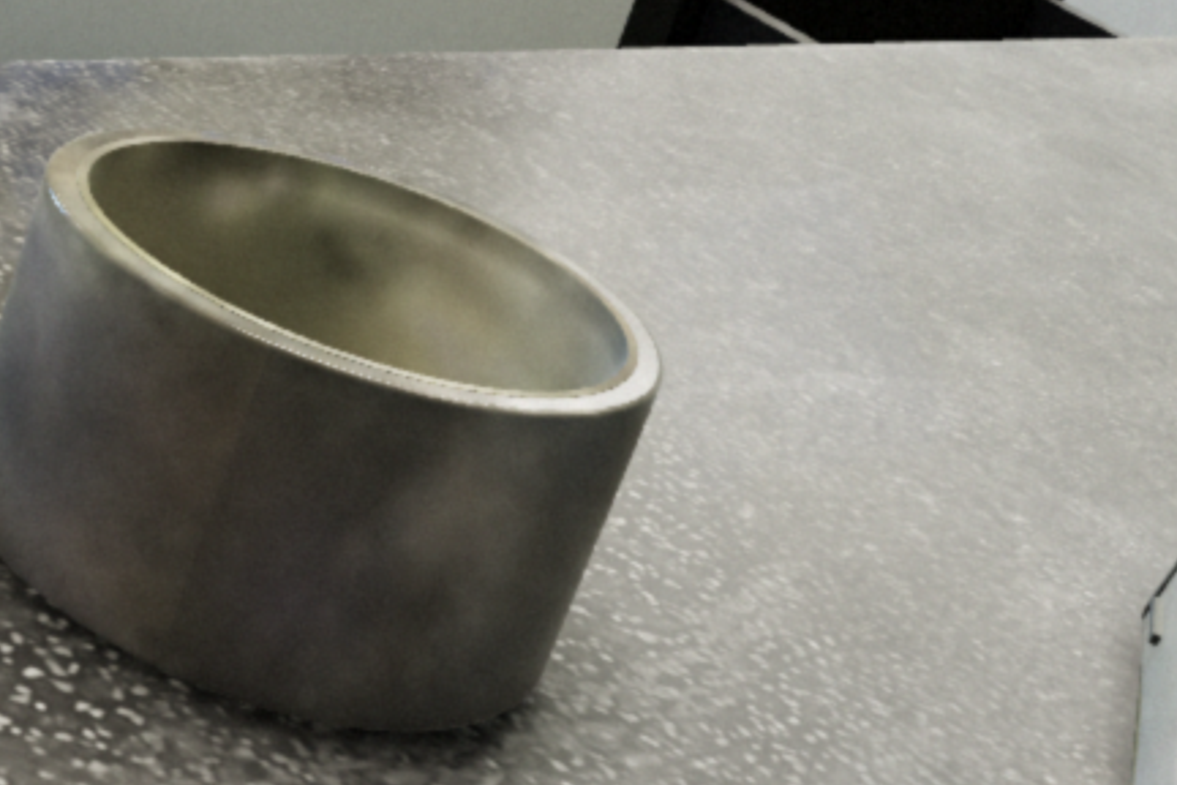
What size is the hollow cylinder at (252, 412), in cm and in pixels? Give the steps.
True size ≈ 8.4 cm
Opposite edges: (2, 312), (593, 549)
Size in pixels = √((593 − 2)² + (549 − 312)²) = 637 px
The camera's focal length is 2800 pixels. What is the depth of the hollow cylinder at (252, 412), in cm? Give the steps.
Depth = focal length × true size / size in pixels = 2800 × 8.4 / 637 = 36.9 cm
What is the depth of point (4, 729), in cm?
34.0
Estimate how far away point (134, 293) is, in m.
0.352
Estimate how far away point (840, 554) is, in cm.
47.1
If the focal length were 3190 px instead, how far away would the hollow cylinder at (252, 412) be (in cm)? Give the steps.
Depth = focal length × true size / size in pixels = 3190 × 8.4 / 637 = 42.1 cm
